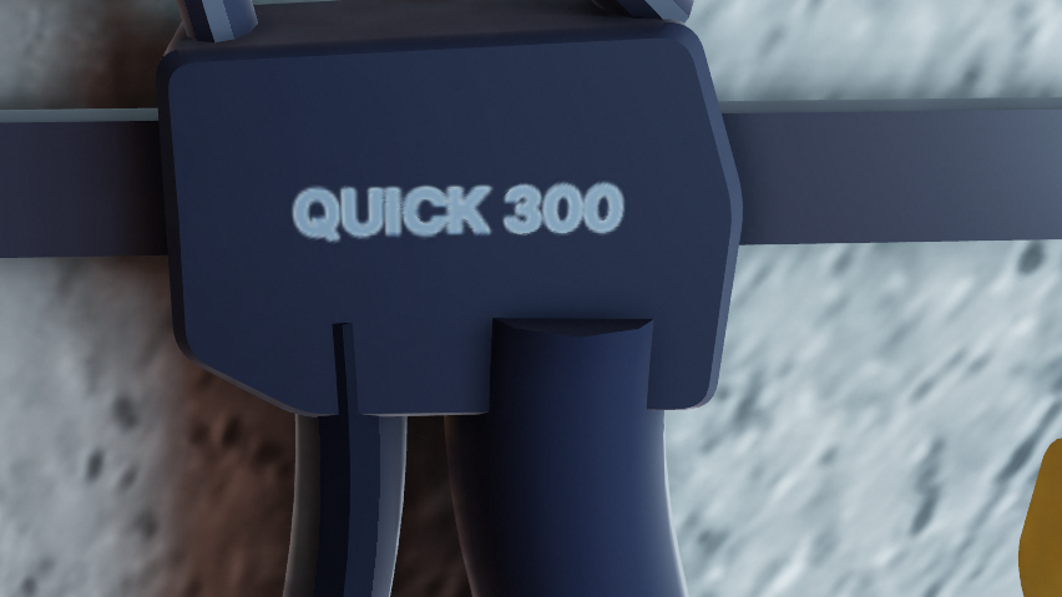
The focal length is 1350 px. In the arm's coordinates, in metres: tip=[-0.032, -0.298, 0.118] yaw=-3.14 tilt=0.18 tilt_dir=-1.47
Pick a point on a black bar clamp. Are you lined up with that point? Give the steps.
Black bar clamp: at (501, 151)
Where the gripper would land: (379, 149)
Error right in the image ≈ 0.015 m
Error up in the image ≈ 0.000 m
Image right, in the arm's axes = (cos(yaw), sin(yaw)) = (cos(-3.14), sin(-3.14)) = (-1.000, -0.002)
Image up, in the arm's axes = (-sin(yaw), cos(yaw)) = (0.002, -1.000)
Move = error right * image right + error up * image up = 0.015 * (-1.000, -0.002) + 0.000 * (0.002, -1.000) = (-0.015, 0.000) m
Target = tip + move = (-0.032, -0.298) + (-0.015, 0.000) = (-0.047, -0.298) m
Length of the move = sqrt((-0.015)^2 + 0.000^2) = 0.015 m
Lined up (within 0.02 m)? 0.015 < 0.02, so yes
